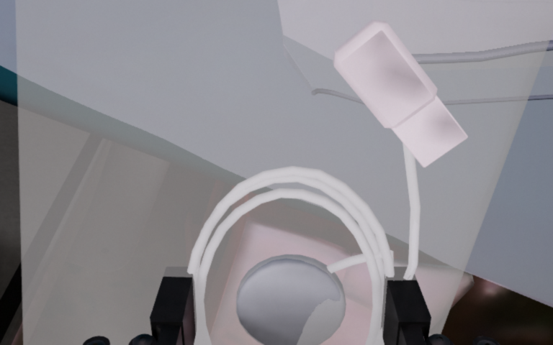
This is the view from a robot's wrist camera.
Depth estimate for the spot at (407,309), please. Report lengths in inches.
Answer: 5.4 inches
What is the true 3D distance from the spot at (457,295) to the spot at (407,309)? Report lengths in inches.
Answer: 28.7 inches
closer to camera: the spot at (298,326) or the spot at (1,253)?
Answer: The spot at (298,326)
For this image, determine the depth of the spot at (18,255). Report lengths in inches.
Answer: 20.4 inches
